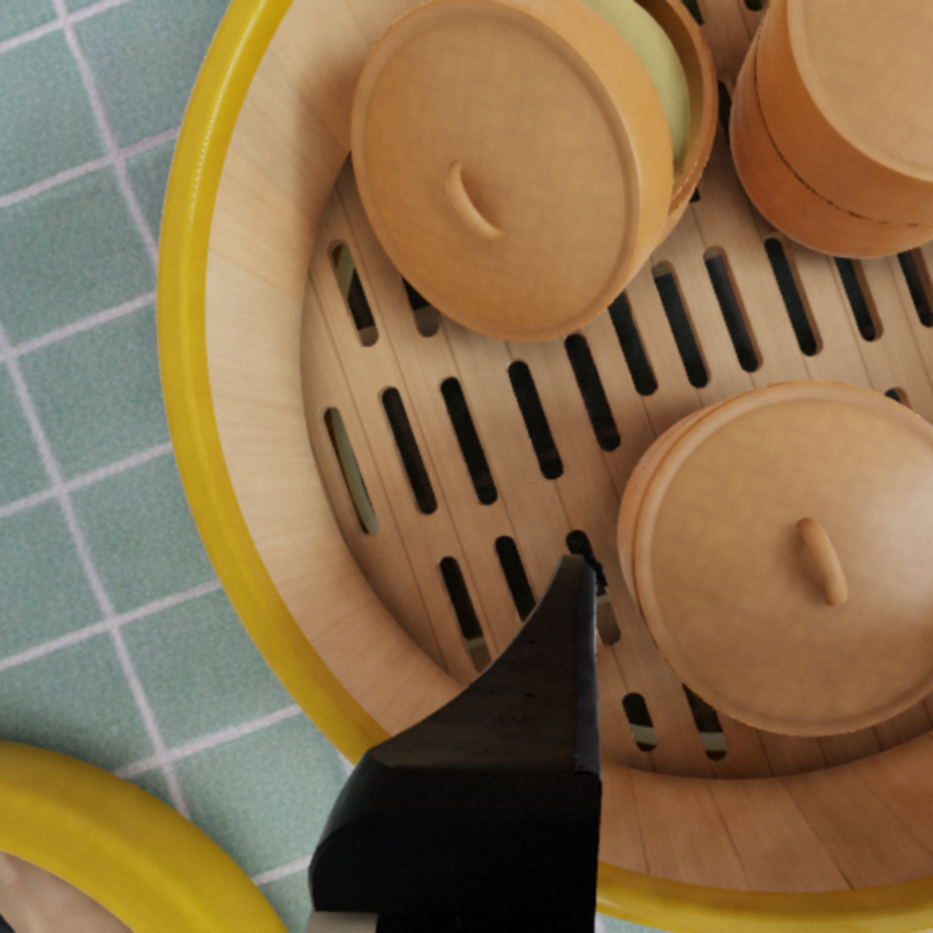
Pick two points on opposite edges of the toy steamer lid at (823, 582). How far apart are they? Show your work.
Physical size ~ 6.1 cm
Endpoints: (731, 398), (890, 717)
Size in the image = sqrt((890 - 731)**2 + (717 - 398)**2) = 356 px
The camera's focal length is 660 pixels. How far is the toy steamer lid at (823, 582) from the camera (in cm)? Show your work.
Distance = focal length * physical size / size in the image = 660 * 6.1 / 356 = 11.3 cm
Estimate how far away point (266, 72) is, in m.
0.120
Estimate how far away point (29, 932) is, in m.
0.156
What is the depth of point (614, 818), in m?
0.133
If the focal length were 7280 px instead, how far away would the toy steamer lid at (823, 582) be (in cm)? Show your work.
Distance = focal length * physical size / size in the image = 7280 * 6.1 / 356 = 124.7 cm
